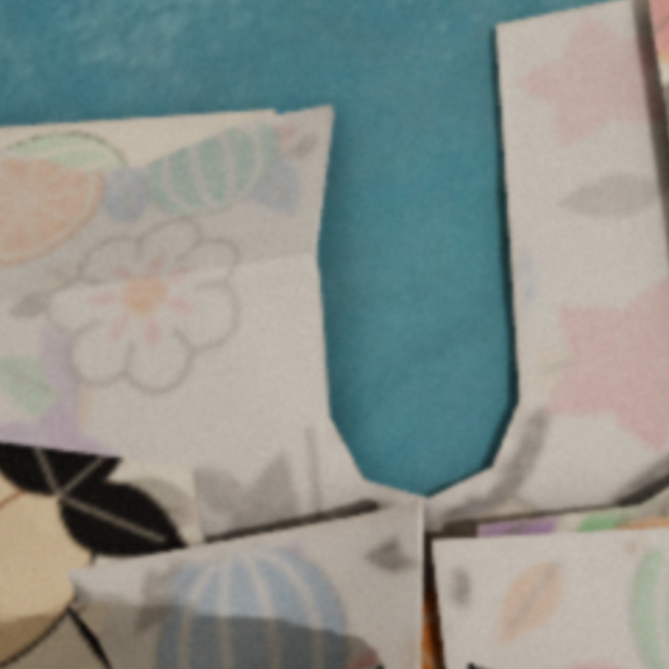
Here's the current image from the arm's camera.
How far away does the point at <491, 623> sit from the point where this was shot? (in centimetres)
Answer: about 26.4 cm
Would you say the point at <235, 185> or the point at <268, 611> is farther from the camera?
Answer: the point at <235, 185>
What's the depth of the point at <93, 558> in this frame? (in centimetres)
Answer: about 30.3 cm
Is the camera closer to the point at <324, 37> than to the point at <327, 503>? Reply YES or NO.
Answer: NO
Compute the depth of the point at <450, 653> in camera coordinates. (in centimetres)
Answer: about 26.4 cm
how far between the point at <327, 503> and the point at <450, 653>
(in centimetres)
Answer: about 4.9 cm
